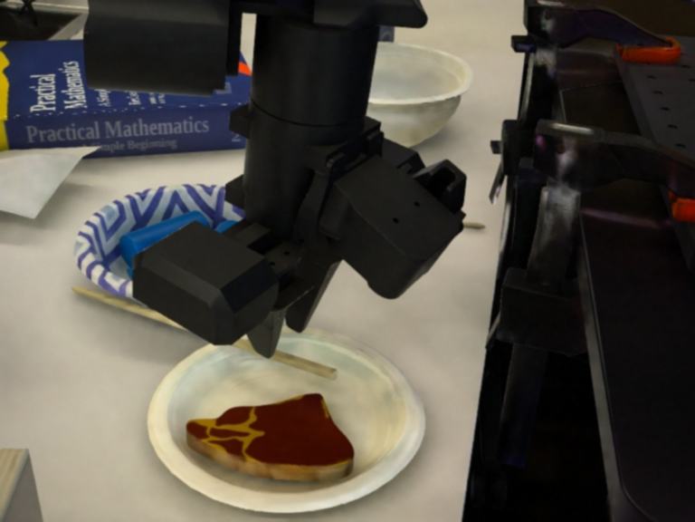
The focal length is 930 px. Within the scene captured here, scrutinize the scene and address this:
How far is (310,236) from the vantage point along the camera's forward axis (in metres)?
0.45

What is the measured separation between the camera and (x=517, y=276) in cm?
48.4

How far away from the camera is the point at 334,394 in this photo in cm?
55.4

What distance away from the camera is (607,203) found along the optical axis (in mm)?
467

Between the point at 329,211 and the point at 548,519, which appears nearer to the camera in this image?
the point at 329,211

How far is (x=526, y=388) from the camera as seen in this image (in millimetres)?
514

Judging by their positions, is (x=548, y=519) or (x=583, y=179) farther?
(x=548, y=519)

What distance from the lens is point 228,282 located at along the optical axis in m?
0.41

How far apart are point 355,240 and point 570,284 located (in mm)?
122

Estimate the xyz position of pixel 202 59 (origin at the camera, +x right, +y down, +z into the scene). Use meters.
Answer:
(-0.063, -0.087, 0.400)

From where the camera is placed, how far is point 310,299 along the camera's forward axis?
53.1cm

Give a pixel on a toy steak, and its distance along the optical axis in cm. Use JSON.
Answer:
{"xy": [279, 433], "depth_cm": 50.3}

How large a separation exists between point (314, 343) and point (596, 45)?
12.00 inches

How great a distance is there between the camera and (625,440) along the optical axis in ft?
1.05

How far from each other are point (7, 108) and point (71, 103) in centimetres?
5.2

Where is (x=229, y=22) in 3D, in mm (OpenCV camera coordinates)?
(-52, -105, 408)

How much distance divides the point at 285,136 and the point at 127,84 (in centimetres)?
7.4

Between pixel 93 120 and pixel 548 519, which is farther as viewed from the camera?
pixel 548 519

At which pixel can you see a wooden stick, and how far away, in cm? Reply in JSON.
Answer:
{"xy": [85, 293], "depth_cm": 62.5}
